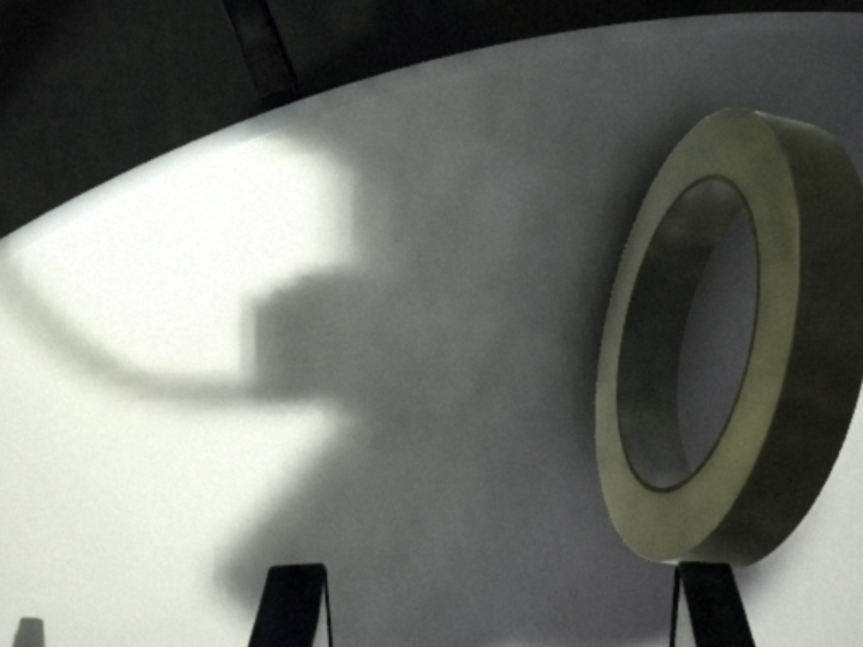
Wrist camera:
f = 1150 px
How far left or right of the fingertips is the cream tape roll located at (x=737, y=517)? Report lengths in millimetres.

right 52 mm

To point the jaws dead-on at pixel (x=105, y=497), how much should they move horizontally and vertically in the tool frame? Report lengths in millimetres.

left 113 mm, then down 85 mm

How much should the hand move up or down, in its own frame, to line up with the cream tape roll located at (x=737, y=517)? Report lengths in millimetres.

down 42 mm

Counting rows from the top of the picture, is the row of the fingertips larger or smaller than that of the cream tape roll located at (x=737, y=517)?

larger

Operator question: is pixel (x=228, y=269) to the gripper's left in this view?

yep

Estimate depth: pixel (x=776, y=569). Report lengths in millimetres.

approximately 384 mm

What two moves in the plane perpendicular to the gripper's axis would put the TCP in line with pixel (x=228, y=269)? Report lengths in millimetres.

left 74 mm, then down 19 mm

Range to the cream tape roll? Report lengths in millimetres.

approximately 248 mm

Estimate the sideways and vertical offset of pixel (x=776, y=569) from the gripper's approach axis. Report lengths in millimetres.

right 95 mm, then down 133 mm

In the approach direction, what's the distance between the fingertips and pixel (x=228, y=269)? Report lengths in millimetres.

approximately 173 mm

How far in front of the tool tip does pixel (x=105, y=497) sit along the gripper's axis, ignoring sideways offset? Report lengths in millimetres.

approximately 159 mm

